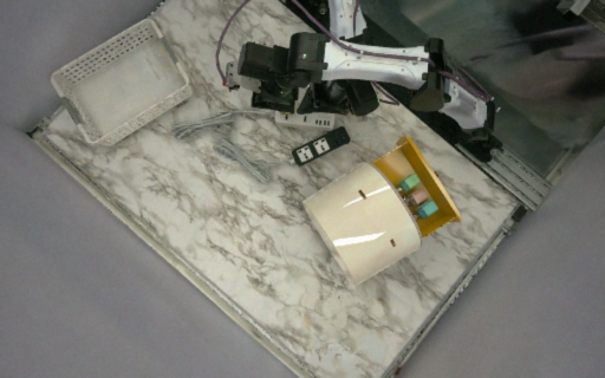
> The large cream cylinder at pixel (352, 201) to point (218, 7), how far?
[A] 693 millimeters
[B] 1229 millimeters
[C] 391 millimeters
[A]
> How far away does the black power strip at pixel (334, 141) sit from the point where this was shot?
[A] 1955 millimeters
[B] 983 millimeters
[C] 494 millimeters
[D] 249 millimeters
[B]
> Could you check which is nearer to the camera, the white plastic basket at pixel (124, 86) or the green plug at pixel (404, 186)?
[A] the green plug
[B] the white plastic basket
[A]
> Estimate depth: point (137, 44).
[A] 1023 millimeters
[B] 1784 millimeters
[A]
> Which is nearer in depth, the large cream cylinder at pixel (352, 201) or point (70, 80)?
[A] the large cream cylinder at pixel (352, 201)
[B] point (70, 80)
[A]
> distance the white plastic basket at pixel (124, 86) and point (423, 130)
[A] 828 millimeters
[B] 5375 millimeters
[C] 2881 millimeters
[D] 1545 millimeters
[A]
